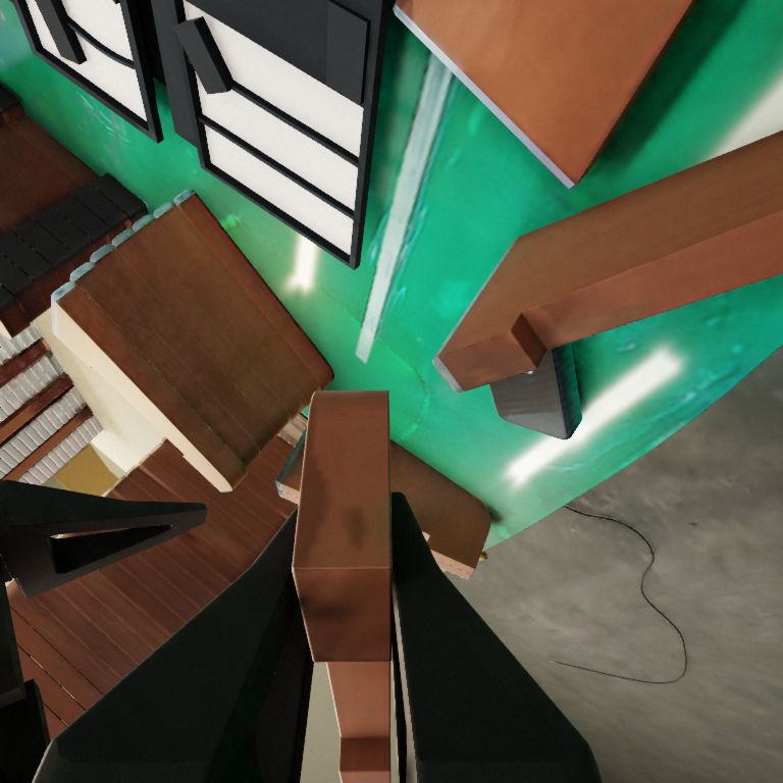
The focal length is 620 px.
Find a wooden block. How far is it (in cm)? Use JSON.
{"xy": [346, 422], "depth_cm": 11.4}
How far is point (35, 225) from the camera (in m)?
0.410
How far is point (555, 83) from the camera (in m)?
0.177
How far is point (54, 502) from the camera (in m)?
0.224
